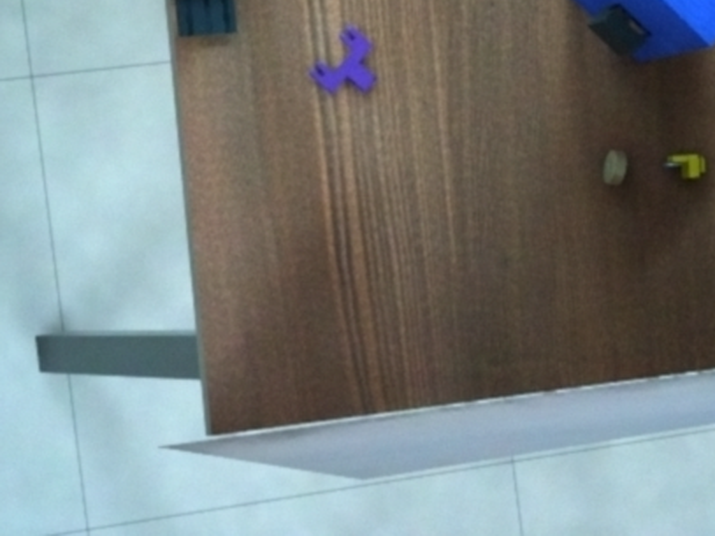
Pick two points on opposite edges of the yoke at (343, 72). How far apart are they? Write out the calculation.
Real size ≈ 7.0 cm
Endpoints: (328, 91), (370, 42)
Apparent size = √((370 − 328)² + (91 − 42)²) = 65 px
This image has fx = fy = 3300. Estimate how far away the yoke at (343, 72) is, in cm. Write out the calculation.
Distance from the camera = focal length × real size / apparent size = 3300 × 7.0 / 65 = 355.4 cm
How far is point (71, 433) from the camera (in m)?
4.336
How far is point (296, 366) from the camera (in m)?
3.498
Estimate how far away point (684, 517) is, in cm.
463.9
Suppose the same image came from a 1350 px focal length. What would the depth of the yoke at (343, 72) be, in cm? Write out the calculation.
Distance from the camera = focal length × real size / apparent size = 1350 × 7.0 / 65 = 145.4 cm
